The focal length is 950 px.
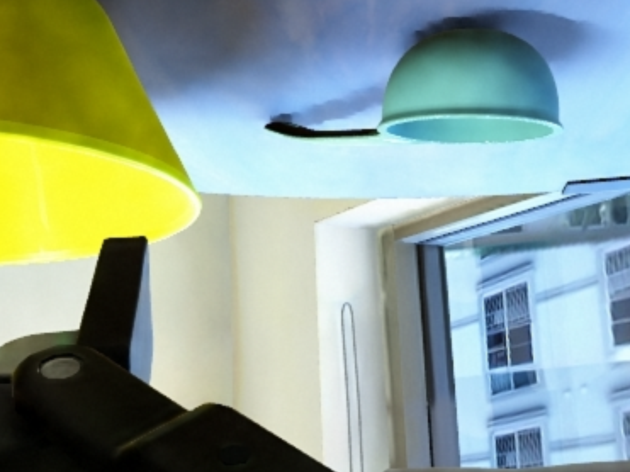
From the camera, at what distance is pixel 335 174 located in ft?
1.703

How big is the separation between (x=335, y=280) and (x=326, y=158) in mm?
1127

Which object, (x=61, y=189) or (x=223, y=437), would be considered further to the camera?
(x=61, y=189)

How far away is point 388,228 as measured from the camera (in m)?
1.648

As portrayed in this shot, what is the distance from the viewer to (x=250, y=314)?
177.3 cm

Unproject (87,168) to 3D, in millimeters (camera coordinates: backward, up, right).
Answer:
(-331, 24, -80)

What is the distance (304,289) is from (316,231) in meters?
0.101

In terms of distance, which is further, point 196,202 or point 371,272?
point 371,272

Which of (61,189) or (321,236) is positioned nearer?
(61,189)

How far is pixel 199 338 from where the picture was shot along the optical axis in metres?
1.791

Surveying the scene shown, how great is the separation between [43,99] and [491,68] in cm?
15.1

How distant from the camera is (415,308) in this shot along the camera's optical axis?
162.8 cm

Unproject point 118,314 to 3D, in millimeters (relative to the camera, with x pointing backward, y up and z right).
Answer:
(-126, -11, -26)

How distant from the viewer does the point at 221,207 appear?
1.872 m

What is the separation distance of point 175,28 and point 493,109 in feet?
0.354

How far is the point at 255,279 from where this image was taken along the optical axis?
176.7 cm

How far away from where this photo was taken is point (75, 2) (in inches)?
9.80
